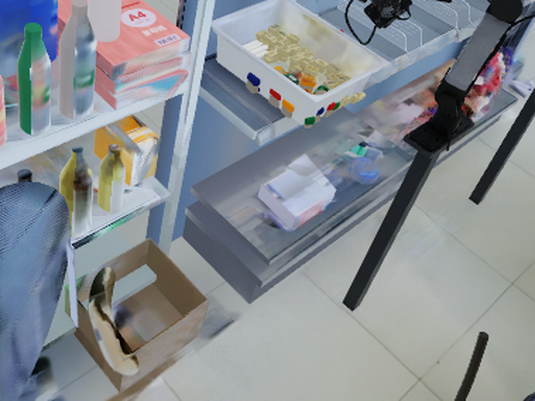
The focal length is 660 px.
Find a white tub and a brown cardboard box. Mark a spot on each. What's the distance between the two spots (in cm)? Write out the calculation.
White tub: pixel (243, 60), depth ≈ 159.7 cm
Brown cardboard box: pixel (167, 318), depth ≈ 196.7 cm
Gap in the image plane ≈ 76.5 cm
Depth gap = 196.7 - 159.7 = 37.0 cm
Straight-line distance = √(gap in the image plane² + depth gap²) = √(76.5² + 37.0²) = 85.0 cm
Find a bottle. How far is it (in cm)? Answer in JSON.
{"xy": [33, 84], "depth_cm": 122.4}
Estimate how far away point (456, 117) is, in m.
1.573
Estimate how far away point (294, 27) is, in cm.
177.0
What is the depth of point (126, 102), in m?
1.416
